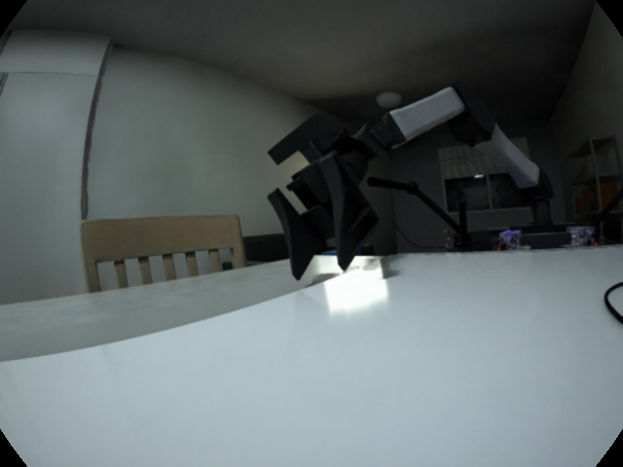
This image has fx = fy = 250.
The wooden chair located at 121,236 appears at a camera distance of four hundred sixty-one millimetres.
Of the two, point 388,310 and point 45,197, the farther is point 45,197.
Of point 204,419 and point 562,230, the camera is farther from point 562,230.
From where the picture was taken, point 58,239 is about one thousand twenty-two millimetres away.
